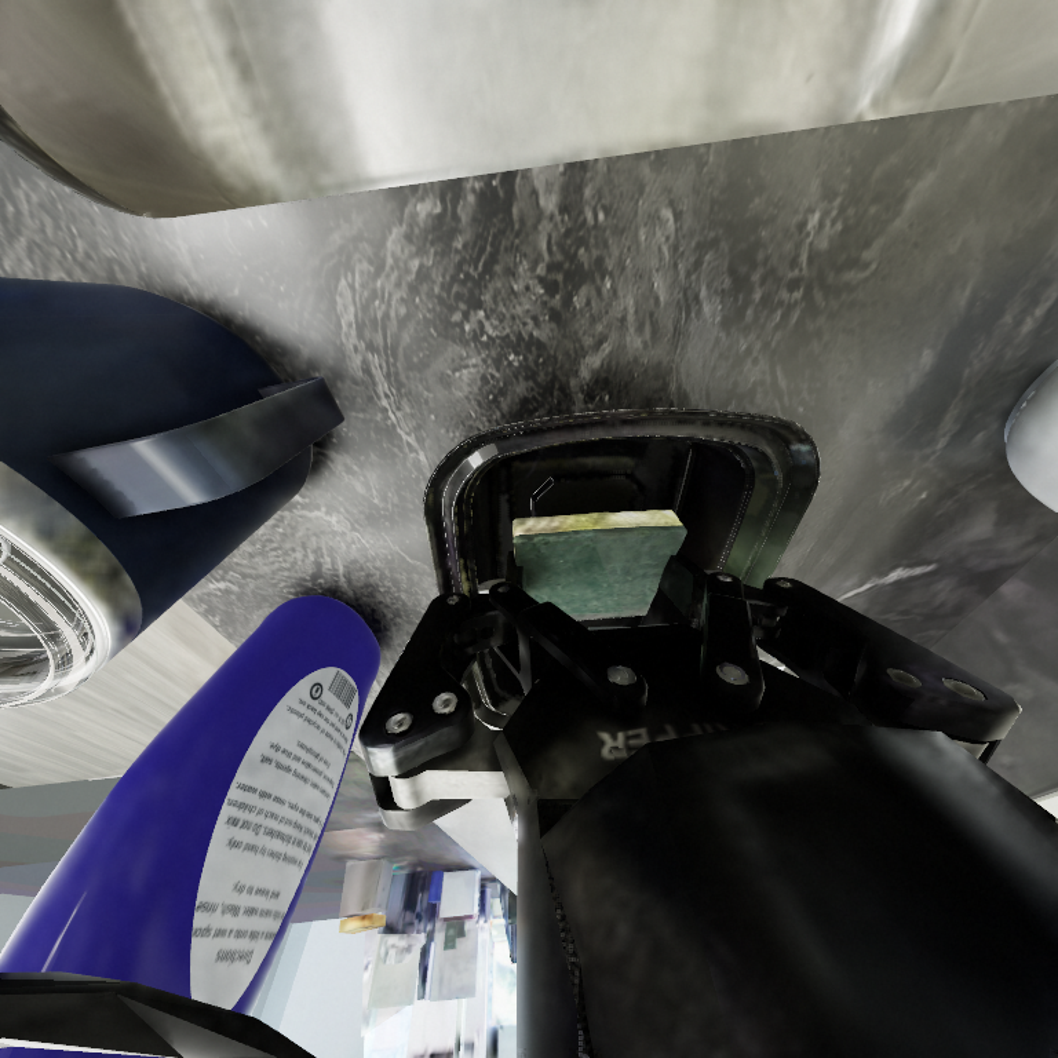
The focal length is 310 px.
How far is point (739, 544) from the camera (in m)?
0.150
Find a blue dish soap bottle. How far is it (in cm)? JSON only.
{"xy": [236, 798], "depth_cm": 12.4}
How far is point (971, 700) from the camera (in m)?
0.066
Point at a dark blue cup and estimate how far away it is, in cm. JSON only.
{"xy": [94, 375], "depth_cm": 7.1}
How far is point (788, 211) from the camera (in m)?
0.111
